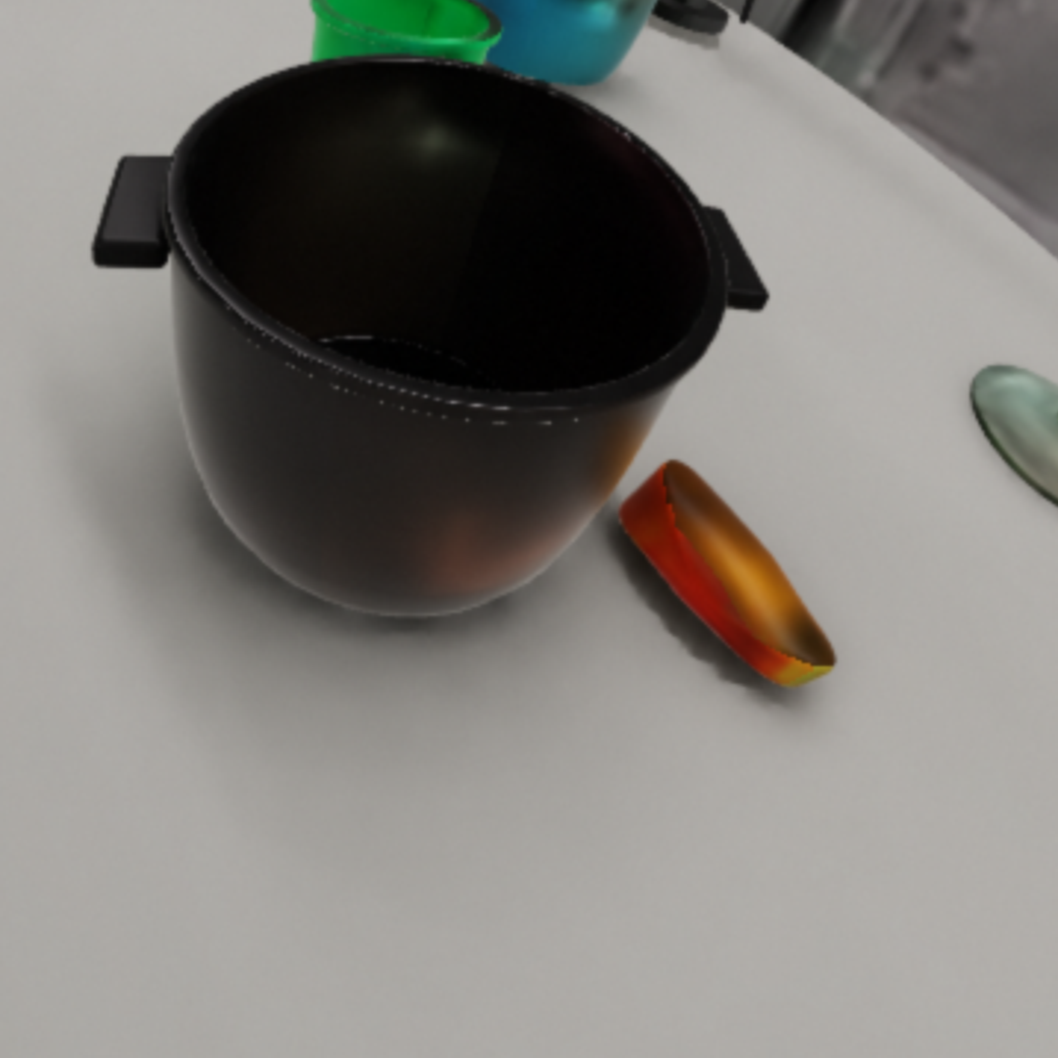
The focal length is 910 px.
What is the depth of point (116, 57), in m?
0.318
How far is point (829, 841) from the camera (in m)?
0.196
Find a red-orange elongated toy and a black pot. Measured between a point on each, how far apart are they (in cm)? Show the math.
Red-orange elongated toy: pixel (673, 526), depth: about 21.6 cm
Black pot: pixel (419, 287), depth: about 24.5 cm
Difference in the image plane: about 9.8 cm
Depth difference = 24.5 - 21.6 = 2.9 cm
Total distance = sqrt(difference in the image plane^2 + depth difference^2) = sqrt(9.8^2 + 2.9^2) = 10.2 cm
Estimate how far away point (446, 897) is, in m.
0.159
